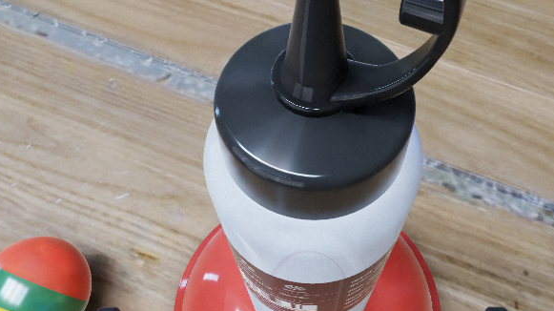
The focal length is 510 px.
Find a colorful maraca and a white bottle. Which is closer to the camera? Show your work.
Colorful maraca: at (53, 299), depth ≈ 27.2 cm
White bottle: at (297, 294), depth ≈ 16.2 cm
Compare the depths: 16.2 < 27.2
Closer to the camera: white bottle
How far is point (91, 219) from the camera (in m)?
0.341
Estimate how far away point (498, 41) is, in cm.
40.5
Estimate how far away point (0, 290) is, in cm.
26.4
